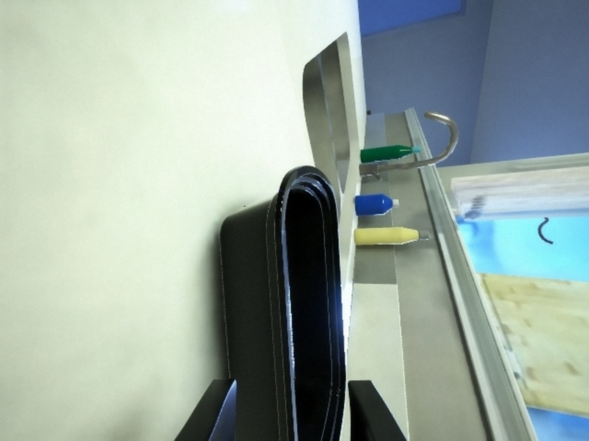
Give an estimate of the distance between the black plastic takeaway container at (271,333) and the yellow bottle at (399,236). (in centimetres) 67.5
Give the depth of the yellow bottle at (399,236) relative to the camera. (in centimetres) 74.3
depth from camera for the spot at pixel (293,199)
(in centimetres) 22.5
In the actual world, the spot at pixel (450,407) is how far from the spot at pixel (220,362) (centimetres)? 51.1
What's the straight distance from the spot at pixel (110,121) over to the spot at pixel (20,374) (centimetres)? 8.1
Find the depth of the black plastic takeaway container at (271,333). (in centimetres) 13.9
